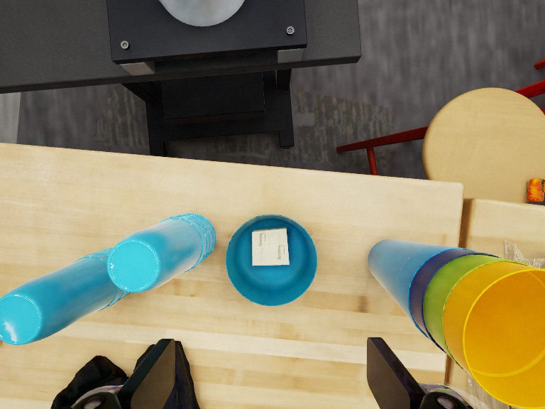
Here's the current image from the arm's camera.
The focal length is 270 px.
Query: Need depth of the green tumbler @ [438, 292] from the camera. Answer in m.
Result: Roughly 0.217 m.
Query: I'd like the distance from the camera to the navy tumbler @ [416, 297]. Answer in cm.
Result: Roughly 24.3 cm.
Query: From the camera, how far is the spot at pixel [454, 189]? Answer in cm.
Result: Roughly 41.0 cm.
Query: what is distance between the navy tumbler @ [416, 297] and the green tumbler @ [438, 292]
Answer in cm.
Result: Roughly 2.9 cm.
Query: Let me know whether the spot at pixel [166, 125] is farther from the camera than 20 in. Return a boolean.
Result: True
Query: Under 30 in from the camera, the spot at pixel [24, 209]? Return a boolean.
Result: True
